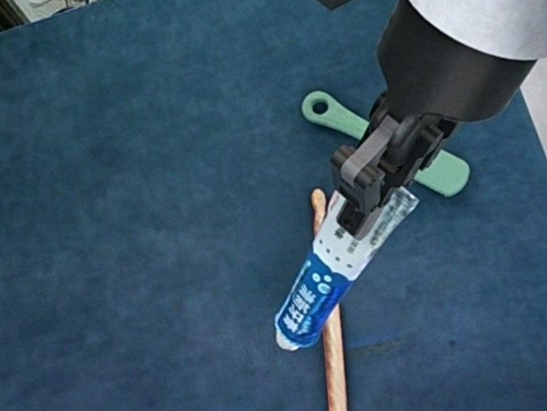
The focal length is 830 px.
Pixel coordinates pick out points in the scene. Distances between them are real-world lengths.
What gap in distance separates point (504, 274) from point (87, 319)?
0.39 meters

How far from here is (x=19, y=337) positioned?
784 mm

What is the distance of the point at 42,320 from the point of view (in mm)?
787

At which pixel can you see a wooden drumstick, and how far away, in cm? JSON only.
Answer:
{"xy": [340, 405], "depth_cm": 71.5}

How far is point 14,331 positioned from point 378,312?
0.35 metres

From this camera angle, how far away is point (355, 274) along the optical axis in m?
0.55

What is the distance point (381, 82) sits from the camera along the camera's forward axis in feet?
2.69

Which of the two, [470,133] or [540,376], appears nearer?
[540,376]

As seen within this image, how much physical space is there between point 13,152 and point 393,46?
0.54 metres

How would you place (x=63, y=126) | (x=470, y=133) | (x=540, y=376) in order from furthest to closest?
(x=63, y=126)
(x=470, y=133)
(x=540, y=376)

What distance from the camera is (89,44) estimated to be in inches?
34.45

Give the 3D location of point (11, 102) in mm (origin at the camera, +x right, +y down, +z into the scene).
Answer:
(-277, -109, 866)

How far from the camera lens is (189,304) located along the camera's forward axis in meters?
0.77

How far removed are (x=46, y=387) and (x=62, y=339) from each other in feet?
0.15

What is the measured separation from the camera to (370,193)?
445mm

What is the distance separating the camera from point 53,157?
83.9cm

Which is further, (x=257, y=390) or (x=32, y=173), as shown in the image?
(x=32, y=173)

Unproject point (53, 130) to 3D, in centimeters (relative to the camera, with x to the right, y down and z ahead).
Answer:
(-22.8, -7.7, 84.9)
